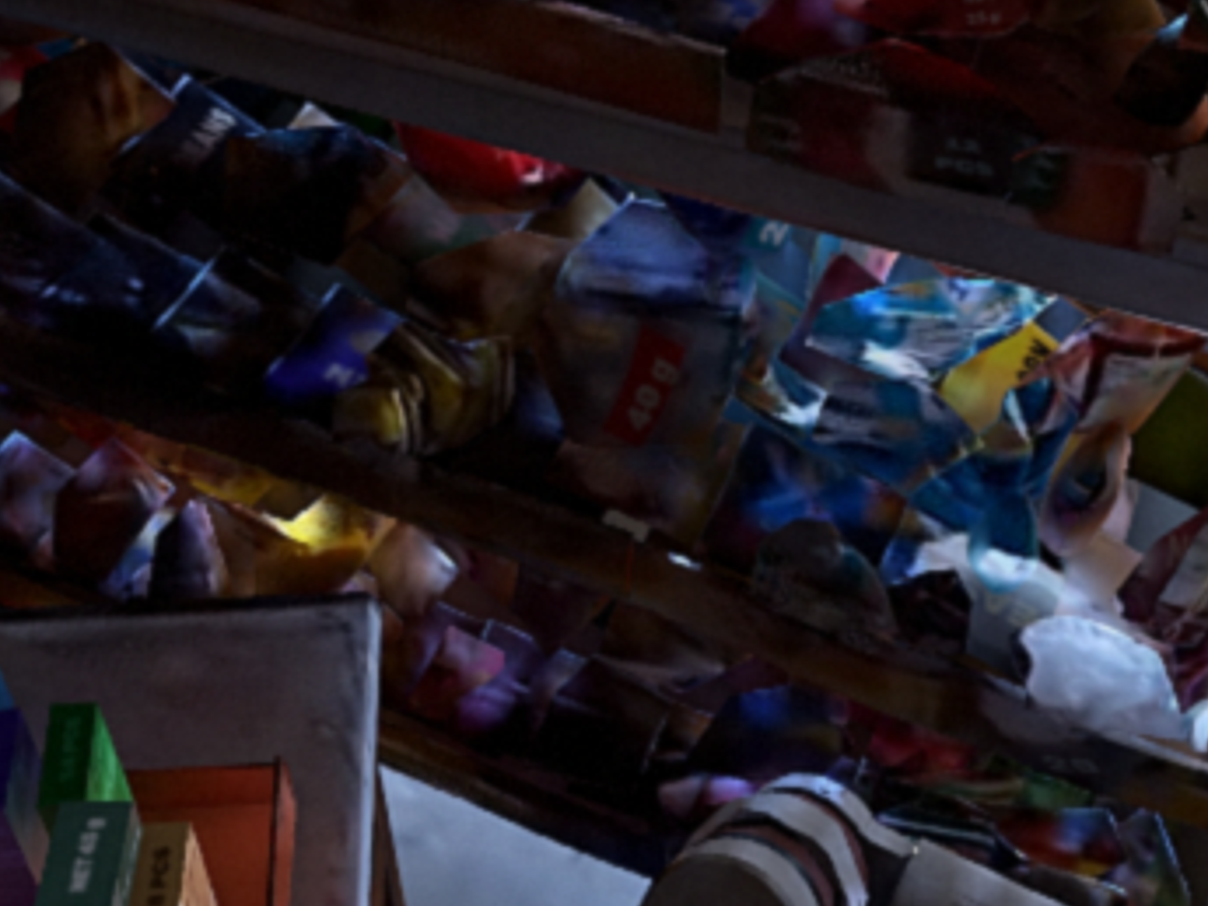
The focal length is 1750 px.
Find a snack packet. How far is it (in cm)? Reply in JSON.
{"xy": [596, 351], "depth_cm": 105.8}
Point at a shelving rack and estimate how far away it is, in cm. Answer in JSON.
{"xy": [1013, 211], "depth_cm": 75.5}
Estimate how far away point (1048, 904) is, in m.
0.493
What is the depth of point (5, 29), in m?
1.314
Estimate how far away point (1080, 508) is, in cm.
97.6
